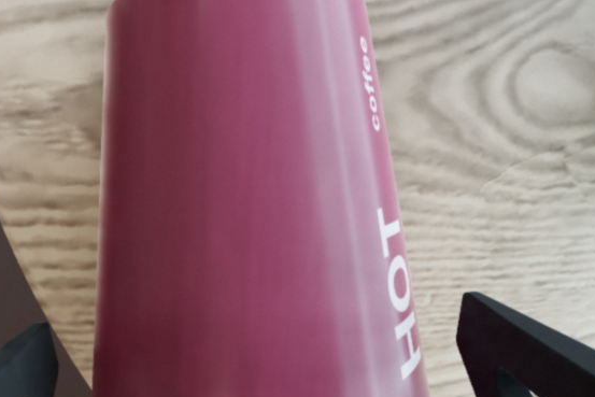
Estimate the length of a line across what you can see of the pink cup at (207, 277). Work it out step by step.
True size ~ 6.3 cm
Endpoints: (96, 277), (410, 277)
Apparent size = 410 - 96 = 314 px
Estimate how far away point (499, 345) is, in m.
0.090
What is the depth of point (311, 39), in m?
0.093
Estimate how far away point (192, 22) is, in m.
0.092
